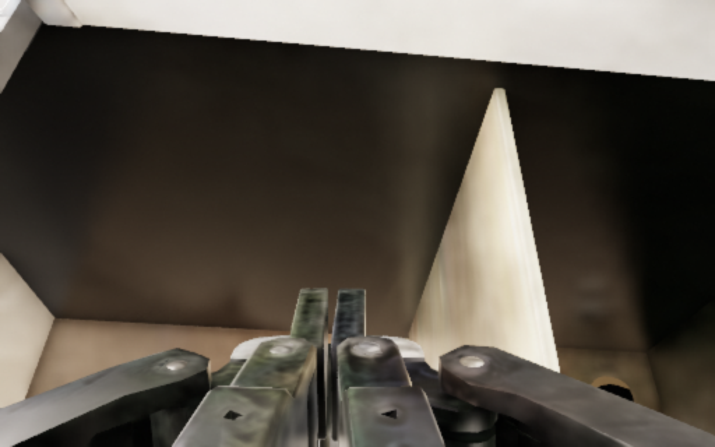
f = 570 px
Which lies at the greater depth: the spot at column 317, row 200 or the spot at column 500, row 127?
the spot at column 317, row 200
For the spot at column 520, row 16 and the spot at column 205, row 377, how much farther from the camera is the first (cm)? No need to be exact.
7cm
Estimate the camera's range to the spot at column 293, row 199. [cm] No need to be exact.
28cm
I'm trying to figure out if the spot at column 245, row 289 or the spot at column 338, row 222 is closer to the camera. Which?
the spot at column 338, row 222
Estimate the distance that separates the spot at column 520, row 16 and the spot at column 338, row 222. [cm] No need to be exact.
15cm
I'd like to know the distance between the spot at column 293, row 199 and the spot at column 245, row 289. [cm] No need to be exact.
10cm
